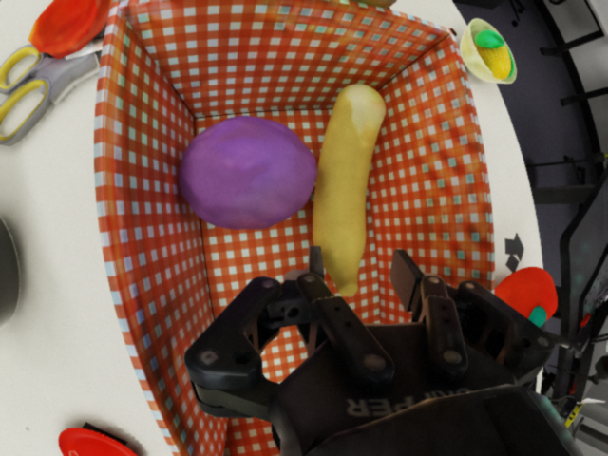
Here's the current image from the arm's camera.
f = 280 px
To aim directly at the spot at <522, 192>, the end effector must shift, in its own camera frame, up.
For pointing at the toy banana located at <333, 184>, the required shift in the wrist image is up.
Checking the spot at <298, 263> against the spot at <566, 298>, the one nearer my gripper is the spot at <298, 263>.
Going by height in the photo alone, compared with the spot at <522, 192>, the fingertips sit lower.
